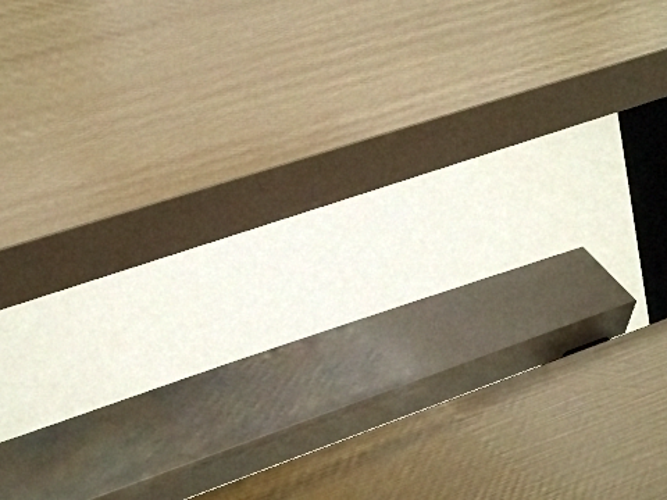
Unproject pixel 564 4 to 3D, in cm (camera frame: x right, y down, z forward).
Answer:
(5.3, -5.6, 20.0)

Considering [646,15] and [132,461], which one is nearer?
[646,15]

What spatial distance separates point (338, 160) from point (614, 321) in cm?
19.0

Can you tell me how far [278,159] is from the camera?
161 mm

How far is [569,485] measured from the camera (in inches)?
10.32

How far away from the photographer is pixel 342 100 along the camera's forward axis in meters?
0.174

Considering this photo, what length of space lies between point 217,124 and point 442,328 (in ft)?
0.522

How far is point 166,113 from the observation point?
0.562ft

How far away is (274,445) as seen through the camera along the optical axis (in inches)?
11.04

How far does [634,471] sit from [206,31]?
182 mm

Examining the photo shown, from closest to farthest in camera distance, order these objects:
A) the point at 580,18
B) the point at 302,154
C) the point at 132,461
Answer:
the point at 302,154 → the point at 580,18 → the point at 132,461

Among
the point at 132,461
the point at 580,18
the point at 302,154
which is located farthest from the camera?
the point at 132,461

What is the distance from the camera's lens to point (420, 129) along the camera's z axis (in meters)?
0.169

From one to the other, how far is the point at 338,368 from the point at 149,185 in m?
0.151

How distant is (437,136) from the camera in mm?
173

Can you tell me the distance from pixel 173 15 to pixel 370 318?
145 millimetres

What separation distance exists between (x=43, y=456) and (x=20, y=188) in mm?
141

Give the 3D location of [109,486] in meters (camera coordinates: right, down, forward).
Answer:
(-0.068, 0.072, 0.262)

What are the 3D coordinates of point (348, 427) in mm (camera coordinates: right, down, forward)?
(5, 60, 292)

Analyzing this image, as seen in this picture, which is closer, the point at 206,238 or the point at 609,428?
the point at 206,238

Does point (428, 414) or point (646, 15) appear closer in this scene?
point (646, 15)

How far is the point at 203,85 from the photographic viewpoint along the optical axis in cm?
17.8

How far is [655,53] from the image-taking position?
0.609 feet
